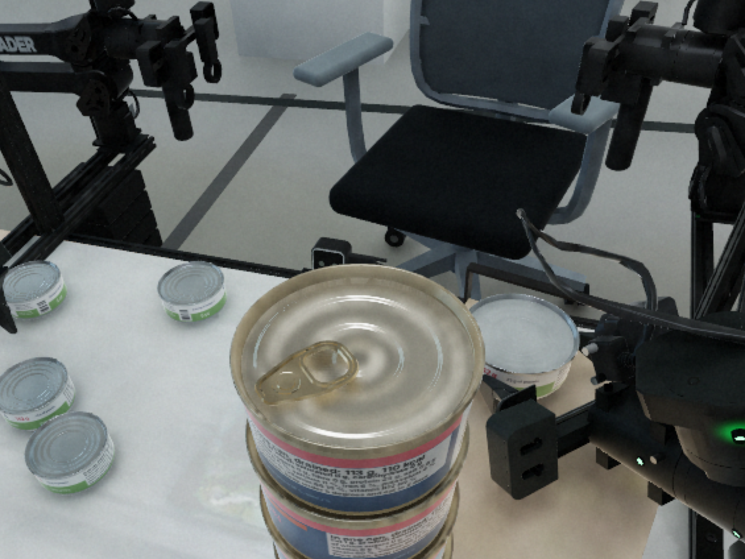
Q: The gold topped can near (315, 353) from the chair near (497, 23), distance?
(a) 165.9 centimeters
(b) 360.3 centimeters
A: a
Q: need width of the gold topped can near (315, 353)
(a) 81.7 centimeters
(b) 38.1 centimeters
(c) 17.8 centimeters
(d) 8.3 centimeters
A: d
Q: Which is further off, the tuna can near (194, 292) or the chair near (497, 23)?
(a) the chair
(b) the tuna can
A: a
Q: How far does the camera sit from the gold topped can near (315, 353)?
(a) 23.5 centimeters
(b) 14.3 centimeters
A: a
